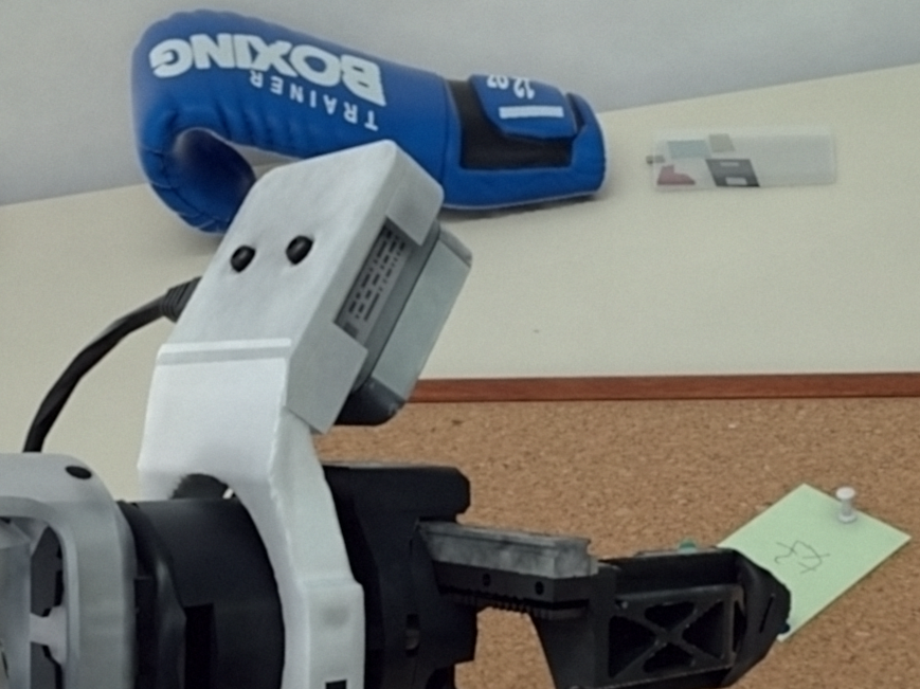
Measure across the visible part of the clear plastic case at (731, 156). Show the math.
True span ~ 11.9 cm
Edge pixels: (646, 159), (834, 153)
Apparent span = sqrt((834 - 646)**2 + (159 - 153)**2) = 188 px
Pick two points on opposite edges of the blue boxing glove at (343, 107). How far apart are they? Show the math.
True span ~ 26.4 cm
Edge pixels: (133, 129), (556, 86)
Apparent span = sqrt((556 - 133)**2 + (129 - 86)**2) = 425 px
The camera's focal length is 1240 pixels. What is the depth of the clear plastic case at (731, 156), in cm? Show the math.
Distance from the camera = focal length * true span / apparent span = 1240 * 11.9 / 188 = 78.5 cm
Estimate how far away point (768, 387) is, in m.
0.557
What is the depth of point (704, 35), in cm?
87.7
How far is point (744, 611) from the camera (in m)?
0.253
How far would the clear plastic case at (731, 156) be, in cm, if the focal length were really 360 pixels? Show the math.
Distance from the camera = focal length * true span / apparent span = 360 * 11.9 / 188 = 22.8 cm
